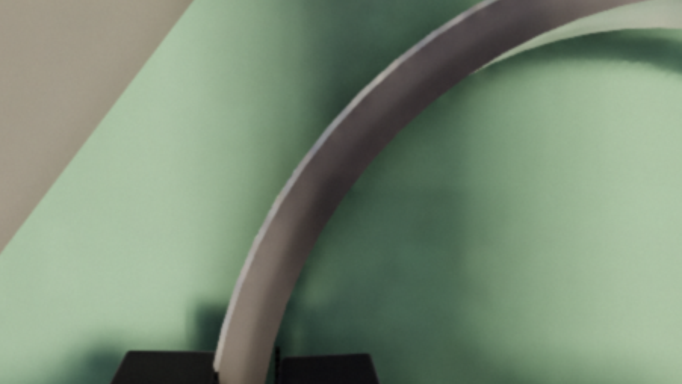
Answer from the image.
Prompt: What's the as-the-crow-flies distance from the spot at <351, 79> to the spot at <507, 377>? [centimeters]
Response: About 4.3 cm.

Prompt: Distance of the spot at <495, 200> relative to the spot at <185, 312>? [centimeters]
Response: About 4.2 cm.

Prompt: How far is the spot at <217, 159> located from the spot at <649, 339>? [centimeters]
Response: About 6.0 cm.

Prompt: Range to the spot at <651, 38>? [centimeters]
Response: About 9.1 cm.

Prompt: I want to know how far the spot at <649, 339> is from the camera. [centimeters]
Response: About 9.0 cm.

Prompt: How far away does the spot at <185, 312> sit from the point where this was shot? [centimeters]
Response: About 8.5 cm.

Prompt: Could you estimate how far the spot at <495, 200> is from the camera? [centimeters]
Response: About 8.9 cm.

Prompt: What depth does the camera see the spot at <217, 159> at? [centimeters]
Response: About 8.6 cm.

